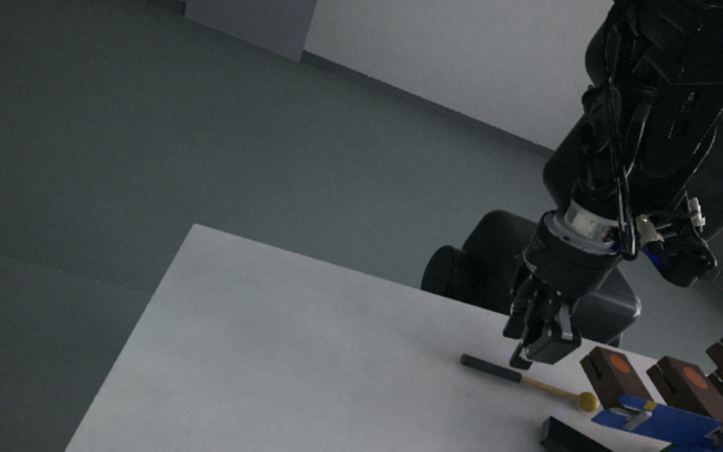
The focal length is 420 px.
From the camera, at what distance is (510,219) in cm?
71.0

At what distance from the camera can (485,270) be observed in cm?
67.4

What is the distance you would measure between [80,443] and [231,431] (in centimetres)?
10.6

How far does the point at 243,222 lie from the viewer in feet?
5.66

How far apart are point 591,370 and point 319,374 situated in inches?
10.61

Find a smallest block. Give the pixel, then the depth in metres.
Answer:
[609, 381], 0.392 metres

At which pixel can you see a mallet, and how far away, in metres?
(591, 403), 0.512 metres

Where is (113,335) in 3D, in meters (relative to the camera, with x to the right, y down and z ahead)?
(-0.682, 0.300, 1.160)

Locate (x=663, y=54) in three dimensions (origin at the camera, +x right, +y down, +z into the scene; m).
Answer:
(0.183, -0.103, 0.255)

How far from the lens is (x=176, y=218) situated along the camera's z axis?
1597 mm

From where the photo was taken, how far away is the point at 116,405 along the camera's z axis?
335 millimetres

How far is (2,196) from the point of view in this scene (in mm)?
1379

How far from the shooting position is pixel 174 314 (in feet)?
1.37

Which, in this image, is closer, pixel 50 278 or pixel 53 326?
pixel 53 326

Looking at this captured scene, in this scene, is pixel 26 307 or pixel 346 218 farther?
pixel 346 218

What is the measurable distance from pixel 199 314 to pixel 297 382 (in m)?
0.12

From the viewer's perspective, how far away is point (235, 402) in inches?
14.65

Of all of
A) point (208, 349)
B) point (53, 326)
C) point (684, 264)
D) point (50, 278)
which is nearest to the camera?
point (684, 264)

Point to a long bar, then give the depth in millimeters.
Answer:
(659, 426), 385 millimeters

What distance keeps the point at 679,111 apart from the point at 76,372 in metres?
1.28
